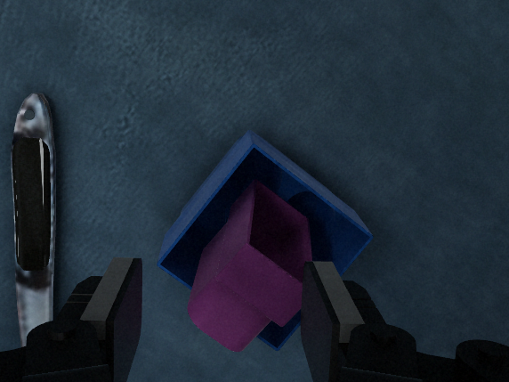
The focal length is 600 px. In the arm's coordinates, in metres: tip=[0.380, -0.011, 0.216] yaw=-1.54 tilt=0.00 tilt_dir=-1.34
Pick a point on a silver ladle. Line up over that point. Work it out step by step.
Silver ladle: at (38, 244)
Where the gripper would land: (222, 185)
Offset right in the image ≈ -0.084 m
Offset up in the image ≈ -0.033 m
Image right, in the arm's axes = (cos(yaw), sin(yaw)) = (cos(-1.54), sin(-1.54)) = (0.031, -1.000)
Image up, in the arm's axes = (-sin(yaw), cos(yaw)) = (1.000, 0.031)
Move = offset right · image right + offset up · image up = -0.084 · (0.031, -1.000) + (-0.033) · (1.000, 0.031) = (-0.036, 0.083) m
Target = tip + move = (0.380, -0.011) + (-0.036, 0.083) = (0.344, 0.072) m
Distance to move = √((-0.036)² + 0.083²) = 0.090 m
Lined up to begin with (within 0.02 m)? 0.090 ≥ 0.02, so no
